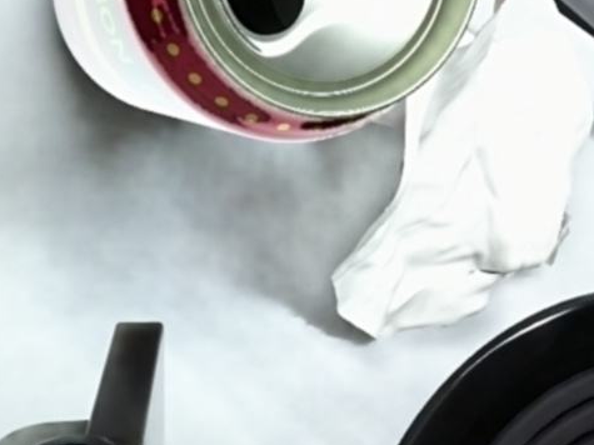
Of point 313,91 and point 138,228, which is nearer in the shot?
point 313,91

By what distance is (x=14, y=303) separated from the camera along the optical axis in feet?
0.925

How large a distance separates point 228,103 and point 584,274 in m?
0.203

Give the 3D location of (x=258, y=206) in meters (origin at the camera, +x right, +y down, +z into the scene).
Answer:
(-0.012, -0.005, 0.303)

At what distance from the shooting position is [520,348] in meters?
0.338

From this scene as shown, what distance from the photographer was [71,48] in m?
0.262

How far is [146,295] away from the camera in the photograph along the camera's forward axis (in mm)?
295

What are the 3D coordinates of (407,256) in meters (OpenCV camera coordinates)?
(0.033, 0.010, 0.308)

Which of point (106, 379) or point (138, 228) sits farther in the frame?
point (138, 228)

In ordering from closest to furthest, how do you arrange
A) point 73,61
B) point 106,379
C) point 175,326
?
point 106,379
point 73,61
point 175,326

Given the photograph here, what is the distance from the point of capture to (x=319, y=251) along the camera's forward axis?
12.27 inches

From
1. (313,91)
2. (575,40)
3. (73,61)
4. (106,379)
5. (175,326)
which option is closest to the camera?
(106,379)

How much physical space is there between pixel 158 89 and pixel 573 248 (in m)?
0.192

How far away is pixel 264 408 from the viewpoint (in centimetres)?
31.4

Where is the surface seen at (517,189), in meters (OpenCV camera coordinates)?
(0.067, -0.010, 0.318)

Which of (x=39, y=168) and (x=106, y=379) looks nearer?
(x=106, y=379)

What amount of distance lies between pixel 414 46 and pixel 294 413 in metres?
0.163

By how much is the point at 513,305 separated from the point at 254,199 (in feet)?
0.319

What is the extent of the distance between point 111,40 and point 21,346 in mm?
116

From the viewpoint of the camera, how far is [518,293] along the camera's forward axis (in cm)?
33.9

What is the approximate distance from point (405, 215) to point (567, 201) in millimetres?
61

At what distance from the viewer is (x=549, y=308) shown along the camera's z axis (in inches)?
13.51

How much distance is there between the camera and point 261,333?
1.015 feet
